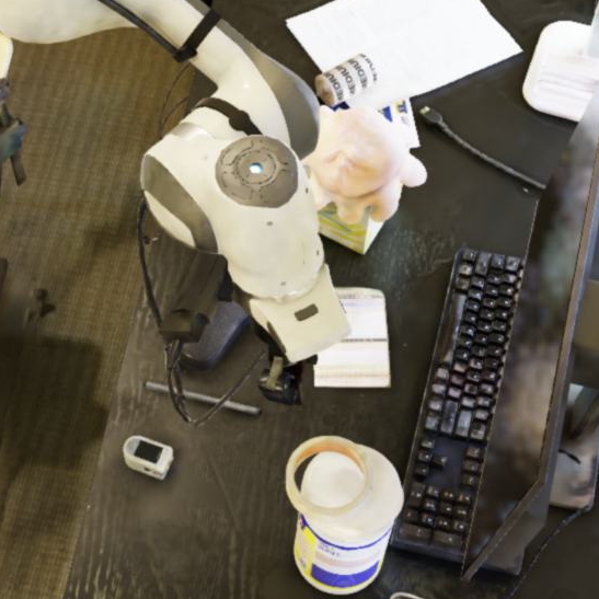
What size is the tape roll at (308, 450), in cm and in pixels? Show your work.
True span: about 9.3 cm
Edges: (285, 479), (373, 479)
Span in pixels = 373 - 285 = 88 px
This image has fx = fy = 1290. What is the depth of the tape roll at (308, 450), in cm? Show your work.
Depth = focal length * true span / span in pixels = 1290 * 9.3 / 88 = 136.3 cm
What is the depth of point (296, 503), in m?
1.384
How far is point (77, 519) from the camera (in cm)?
240.8
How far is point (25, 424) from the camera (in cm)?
250.5
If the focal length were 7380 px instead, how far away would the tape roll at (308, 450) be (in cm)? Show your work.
Depth = focal length * true span / span in pixels = 7380 * 9.3 / 88 = 779.9 cm
